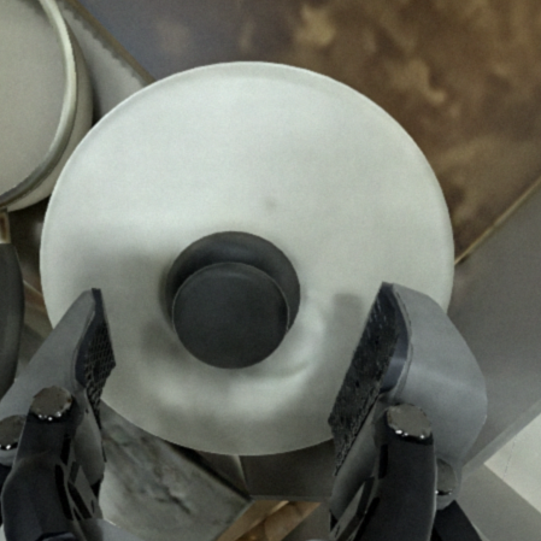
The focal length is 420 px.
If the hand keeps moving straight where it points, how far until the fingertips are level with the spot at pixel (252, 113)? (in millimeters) 33 millimetres
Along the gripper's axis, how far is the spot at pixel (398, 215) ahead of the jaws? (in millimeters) 24 millimetres
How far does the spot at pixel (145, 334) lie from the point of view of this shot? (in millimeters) 157 millimetres
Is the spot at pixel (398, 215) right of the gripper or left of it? right
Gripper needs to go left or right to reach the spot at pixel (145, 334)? left
